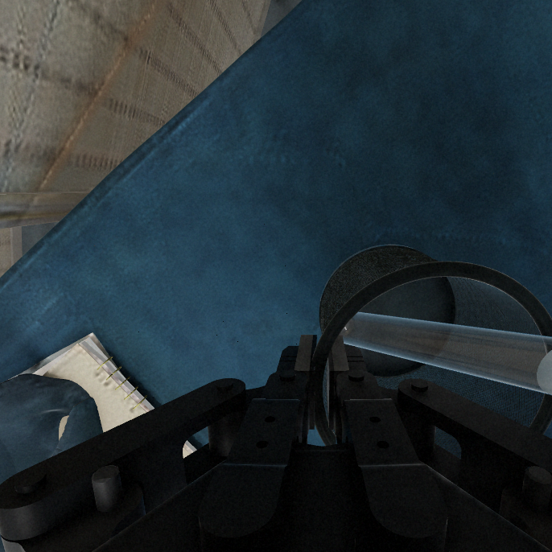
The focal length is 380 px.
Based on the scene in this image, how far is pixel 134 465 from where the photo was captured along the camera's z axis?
85mm

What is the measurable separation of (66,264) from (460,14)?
1.079ft

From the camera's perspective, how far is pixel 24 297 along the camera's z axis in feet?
1.05

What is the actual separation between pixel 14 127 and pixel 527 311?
373mm

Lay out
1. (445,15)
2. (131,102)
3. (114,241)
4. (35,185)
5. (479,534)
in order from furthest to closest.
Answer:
(131,102) → (35,185) → (114,241) → (445,15) → (479,534)

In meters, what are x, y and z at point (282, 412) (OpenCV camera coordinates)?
(0.002, 0.032, 0.087)

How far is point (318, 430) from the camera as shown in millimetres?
132

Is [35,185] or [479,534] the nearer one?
[479,534]

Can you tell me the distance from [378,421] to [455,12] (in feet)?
0.91

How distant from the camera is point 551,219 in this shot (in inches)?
10.19

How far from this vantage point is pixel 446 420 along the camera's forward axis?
8.9cm

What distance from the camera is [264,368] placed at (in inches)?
12.17

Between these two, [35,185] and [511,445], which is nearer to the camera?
[511,445]

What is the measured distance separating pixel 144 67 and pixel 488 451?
21.00 inches

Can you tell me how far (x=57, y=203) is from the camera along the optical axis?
1.306 ft

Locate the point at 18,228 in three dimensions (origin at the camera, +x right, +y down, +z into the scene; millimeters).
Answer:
(-643, -115, 1058)

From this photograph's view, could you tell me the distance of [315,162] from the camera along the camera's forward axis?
27.3 centimetres

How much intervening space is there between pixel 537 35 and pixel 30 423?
17.93 inches

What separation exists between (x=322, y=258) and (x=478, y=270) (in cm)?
17.3

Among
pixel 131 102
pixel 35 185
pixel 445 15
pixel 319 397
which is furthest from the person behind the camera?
pixel 131 102

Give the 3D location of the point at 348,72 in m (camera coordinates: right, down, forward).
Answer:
(0.051, -0.136, 0.259)

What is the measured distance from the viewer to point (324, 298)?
0.684 feet
